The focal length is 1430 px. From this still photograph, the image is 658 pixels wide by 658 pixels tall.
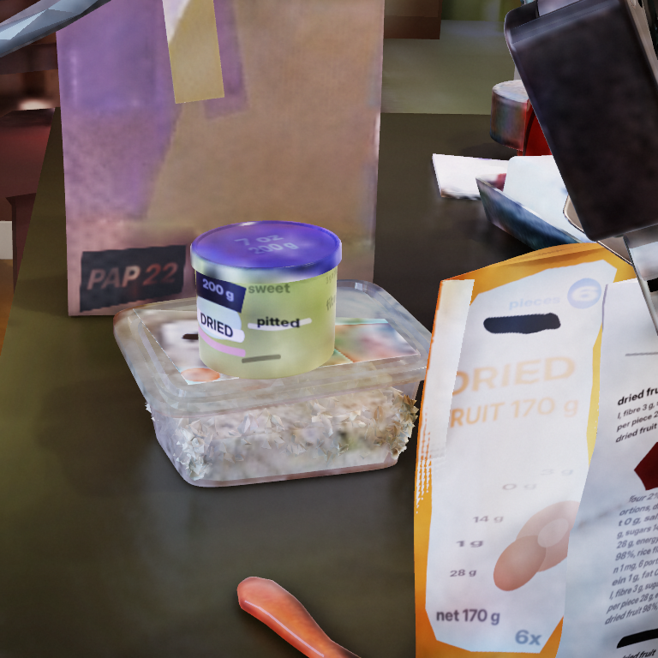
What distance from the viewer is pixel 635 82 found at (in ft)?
0.98

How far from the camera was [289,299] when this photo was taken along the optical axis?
0.77 meters

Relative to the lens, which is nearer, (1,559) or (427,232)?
(1,559)

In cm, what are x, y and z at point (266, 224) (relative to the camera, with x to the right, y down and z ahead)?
(-3.6, -6.0, 83.0)

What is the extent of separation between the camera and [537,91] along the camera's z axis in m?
0.30

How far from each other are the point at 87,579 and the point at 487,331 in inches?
9.80

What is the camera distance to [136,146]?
3.224ft

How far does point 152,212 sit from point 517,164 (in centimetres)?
39.0

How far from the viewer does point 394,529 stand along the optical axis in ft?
2.49

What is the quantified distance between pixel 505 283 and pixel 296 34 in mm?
429

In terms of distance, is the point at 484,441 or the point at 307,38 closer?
the point at 484,441

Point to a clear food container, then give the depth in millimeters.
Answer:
(176, 365), 790 millimeters

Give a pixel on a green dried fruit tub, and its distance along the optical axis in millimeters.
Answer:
(275, 343), 772 millimeters

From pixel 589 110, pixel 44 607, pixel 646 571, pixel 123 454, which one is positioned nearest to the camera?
pixel 589 110

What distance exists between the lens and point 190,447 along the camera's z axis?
77.3 cm

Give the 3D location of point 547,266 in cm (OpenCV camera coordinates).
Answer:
(9.1, -2.6, 59.4)

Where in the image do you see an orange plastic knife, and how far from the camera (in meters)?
(296, 625), 0.651 meters

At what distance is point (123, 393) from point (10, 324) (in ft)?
0.48

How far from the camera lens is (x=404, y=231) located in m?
1.26

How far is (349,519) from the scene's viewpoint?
0.77 meters
